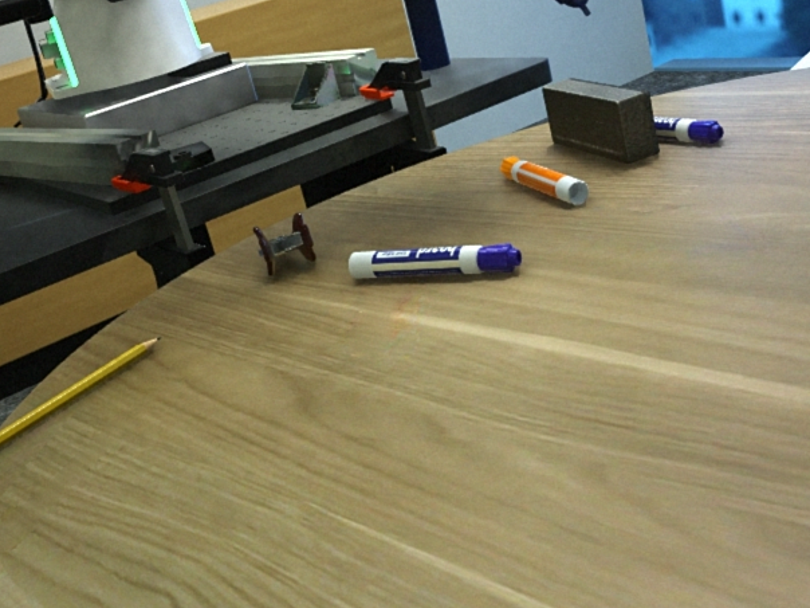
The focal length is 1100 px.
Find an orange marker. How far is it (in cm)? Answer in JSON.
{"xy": [551, 180], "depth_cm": 79.5}
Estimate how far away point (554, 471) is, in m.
0.457
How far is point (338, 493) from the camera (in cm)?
48.1
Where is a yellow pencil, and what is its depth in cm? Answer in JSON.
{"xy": [91, 379], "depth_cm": 66.1}
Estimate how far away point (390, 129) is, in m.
1.050
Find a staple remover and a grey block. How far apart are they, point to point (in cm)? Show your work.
Staple remover: at (297, 236), depth ≈ 78.3 cm
Grey block: at (632, 132), depth ≈ 83.3 cm
Difference across the image ≈ 25.8 cm
Depth difference = 83.3 - 78.3 = 5.0 cm
Straight-line distance = sqrt(difference across the image^2 + depth difference^2) = sqrt(25.8^2 + 5.0^2) = 26.3 cm
